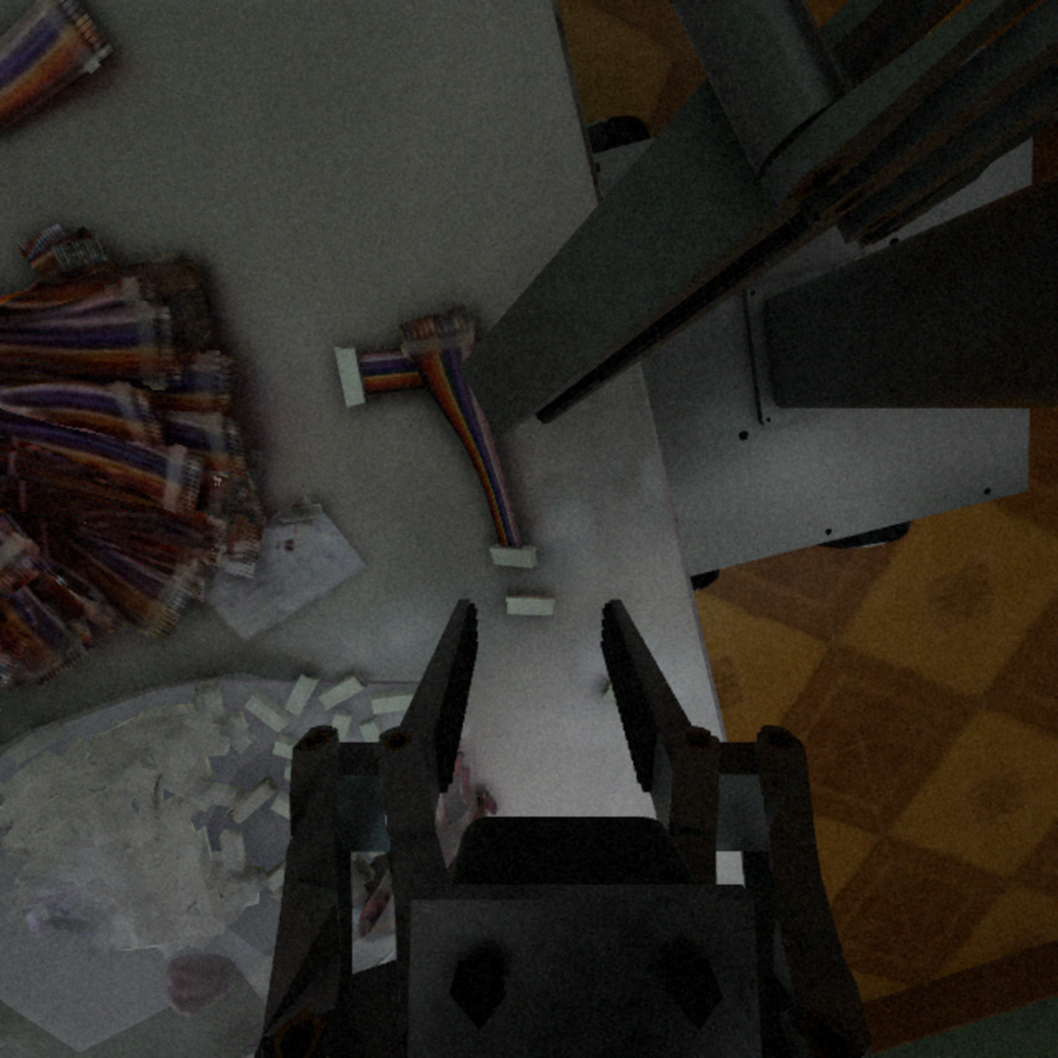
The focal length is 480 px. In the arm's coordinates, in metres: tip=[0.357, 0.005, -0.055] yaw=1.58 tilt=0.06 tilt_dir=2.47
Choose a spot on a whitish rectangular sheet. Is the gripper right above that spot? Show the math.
Whitish rectangular sheet: pixel (328, 559)
Where the gripper would land: (536, 601)
Gap right in the image ≈ -0.091 m
Gap up in the image ≈ 0.021 m
Image right, in the arm's axes = (cos(yaw), sin(yaw)) = (cos(1.58), sin(1.58)) = (-0.009, 1.000)
Image up, in the arm's axes = (-sin(yaw), cos(yaw)) = (-1.000, -0.009)
Move = gap right · image right + gap up · image up = -0.091 · (-0.009, 1.000) + 0.021 · (-1.000, -0.009) = (-0.020, -0.091) m
Goal = tip + move = (0.357, 0.005) + (-0.020, -0.091) = (0.337, -0.086) m
Distance to move = √((-0.020)² + (-0.091)²) = 0.093 m
Lined up (within 0.02 m)? 0.093 ≥ 0.02, so no
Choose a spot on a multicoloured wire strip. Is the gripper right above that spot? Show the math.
Multicoloured wire strip: pixel (437, 362)
Where the gripper would land: (536, 601)
Gap right in the image ≈ -0.038 m
Gap up in the image ≈ 0.101 m
Image right, in the arm's axes = (cos(yaw), sin(yaw)) = (cos(1.58), sin(1.58)) = (-0.009, 1.000)
Image up, in the arm's axes = (-sin(yaw), cos(yaw)) = (-1.000, -0.009)
Move = gap right · image right + gap up · image up = -0.038 · (-0.009, 1.000) + 0.101 · (-1.000, -0.009) = (-0.101, -0.039) m
Goal = tip + move = (0.357, 0.005) + (-0.101, -0.039) = (0.256, -0.034) m
Distance to move = √((-0.101)² + (-0.039)²) = 0.108 m
Lined up (within 0.02 m)? 0.108 ≥ 0.02, so no
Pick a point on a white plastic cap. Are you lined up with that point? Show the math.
White plastic cap: pixel (354, 379)
Where the gripper would land: (536, 601)
Gap right in the image ≈ -0.071 m
Gap up in the image ≈ 0.096 m
Image right, in the arm's axes = (cos(yaw), sin(yaw)) = (cos(1.58), sin(1.58)) = (-0.009, 1.000)
Image up, in the arm's axes = (-sin(yaw), cos(yaw)) = (-1.000, -0.009)
Move = gap right · image right + gap up · image up = -0.071 · (-0.009, 1.000) + 0.096 · (-1.000, -0.009) = (-0.095, -0.072) m
Goal = tip + move = (0.357, 0.005) + (-0.095, -0.072) = (0.262, -0.067) m
Distance to move = √((-0.095)² + (-0.072)²) = 0.119 m
Lined up (within 0.02 m)? 0.119 ≥ 0.02, so no
